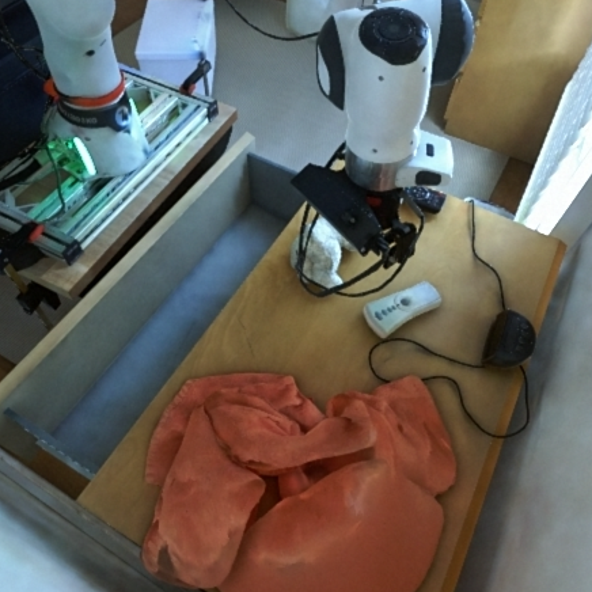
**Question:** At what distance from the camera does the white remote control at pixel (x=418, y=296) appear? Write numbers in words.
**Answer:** seven hundred ninety-eight millimetres

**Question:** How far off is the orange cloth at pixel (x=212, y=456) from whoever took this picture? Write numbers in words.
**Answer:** five hundred ninety-five millimetres

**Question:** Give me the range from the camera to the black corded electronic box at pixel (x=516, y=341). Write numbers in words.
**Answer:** seven hundred forty-seven millimetres

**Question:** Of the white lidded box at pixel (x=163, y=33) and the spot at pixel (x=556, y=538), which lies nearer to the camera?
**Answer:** the spot at pixel (x=556, y=538)

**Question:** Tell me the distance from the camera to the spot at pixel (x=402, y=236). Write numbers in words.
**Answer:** six hundred forty-one millimetres

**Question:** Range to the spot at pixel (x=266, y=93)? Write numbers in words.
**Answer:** two thousand three hundred eighty-eight millimetres

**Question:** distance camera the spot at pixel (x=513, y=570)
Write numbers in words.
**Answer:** five hundred fifty-nine millimetres

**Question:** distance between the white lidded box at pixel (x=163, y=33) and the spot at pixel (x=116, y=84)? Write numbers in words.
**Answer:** one thousand six hundred three millimetres

